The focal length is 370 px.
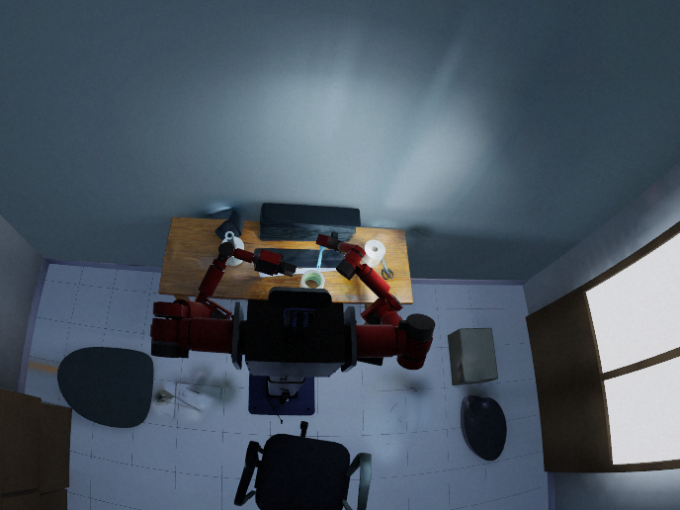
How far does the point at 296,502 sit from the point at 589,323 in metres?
2.098

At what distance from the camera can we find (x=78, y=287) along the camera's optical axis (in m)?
2.265

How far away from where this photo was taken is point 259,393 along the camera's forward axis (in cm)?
221.1

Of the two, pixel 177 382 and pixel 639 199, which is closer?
pixel 639 199

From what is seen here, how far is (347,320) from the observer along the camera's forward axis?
3.775 ft

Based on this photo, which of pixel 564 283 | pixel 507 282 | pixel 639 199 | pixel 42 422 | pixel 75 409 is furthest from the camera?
pixel 507 282

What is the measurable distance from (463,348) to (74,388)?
2.628m

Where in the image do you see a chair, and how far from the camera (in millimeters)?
(287,472), 1594 millimeters

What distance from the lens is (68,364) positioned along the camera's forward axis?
6.408 ft

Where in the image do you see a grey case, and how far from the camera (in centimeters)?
[473, 345], 243.3 centimeters

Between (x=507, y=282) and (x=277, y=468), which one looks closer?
(x=277, y=468)

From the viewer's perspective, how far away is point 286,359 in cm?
100.1

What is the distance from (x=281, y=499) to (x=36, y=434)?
1.454m

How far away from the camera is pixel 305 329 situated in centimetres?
104.2

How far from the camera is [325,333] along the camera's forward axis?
1054 mm

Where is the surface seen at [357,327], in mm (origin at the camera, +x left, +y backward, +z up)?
(-54, -1155, -228)

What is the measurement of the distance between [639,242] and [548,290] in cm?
95.6

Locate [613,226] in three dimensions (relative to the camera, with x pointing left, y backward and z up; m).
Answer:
(-1.772, -1.962, 0.167)

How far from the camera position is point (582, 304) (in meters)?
2.176
